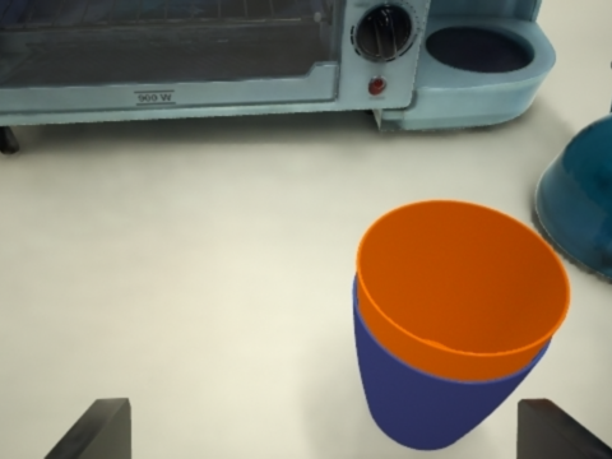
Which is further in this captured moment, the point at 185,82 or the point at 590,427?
the point at 185,82

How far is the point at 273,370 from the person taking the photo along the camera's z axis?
11.74 inches

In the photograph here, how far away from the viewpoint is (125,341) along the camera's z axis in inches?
12.12

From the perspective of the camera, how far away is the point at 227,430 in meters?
0.274

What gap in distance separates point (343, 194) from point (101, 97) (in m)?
0.176

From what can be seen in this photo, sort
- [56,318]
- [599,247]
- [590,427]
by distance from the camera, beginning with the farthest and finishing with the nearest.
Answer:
[599,247] > [56,318] > [590,427]

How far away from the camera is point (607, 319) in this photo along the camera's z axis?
0.329 meters

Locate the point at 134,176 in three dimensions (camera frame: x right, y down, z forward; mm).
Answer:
(-121, -37, 407)

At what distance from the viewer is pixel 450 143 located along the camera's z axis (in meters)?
0.447

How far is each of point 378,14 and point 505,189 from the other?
0.148 metres

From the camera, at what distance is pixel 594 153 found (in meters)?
0.344

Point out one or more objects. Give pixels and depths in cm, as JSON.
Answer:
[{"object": "orange cup", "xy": [422, 268], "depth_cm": 26.8}, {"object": "blue cup", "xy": [450, 404], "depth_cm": 21.7}]

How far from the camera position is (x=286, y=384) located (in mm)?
293

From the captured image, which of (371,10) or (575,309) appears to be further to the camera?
(371,10)

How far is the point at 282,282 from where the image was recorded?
0.341 meters

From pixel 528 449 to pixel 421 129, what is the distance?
0.347m

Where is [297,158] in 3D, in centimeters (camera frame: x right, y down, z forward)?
(-0.6, -5.2, 42.8)

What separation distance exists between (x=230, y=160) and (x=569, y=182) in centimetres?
22.5
